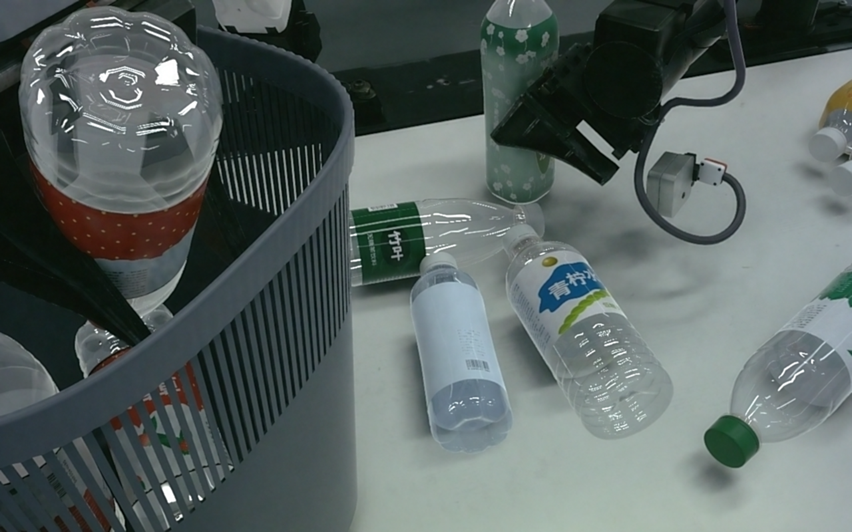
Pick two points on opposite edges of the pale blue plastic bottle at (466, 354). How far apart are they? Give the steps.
Real span ≈ 5.4 cm
Opposite edges: (422, 366), (493, 348)
Apparent span = √((493 − 422)² + (366 − 348)²) = 73 px
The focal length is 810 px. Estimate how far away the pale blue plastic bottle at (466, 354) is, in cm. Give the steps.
Depth = focal length × real span ÷ apparent span = 810 × 5.4 ÷ 73 = 59.9 cm
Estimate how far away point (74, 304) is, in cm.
34.4
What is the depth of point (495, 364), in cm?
57.3
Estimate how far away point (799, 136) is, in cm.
84.7
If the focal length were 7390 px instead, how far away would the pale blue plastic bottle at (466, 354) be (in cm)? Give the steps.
Depth = focal length × real span ÷ apparent span = 7390 × 5.4 ÷ 73 = 546.7 cm
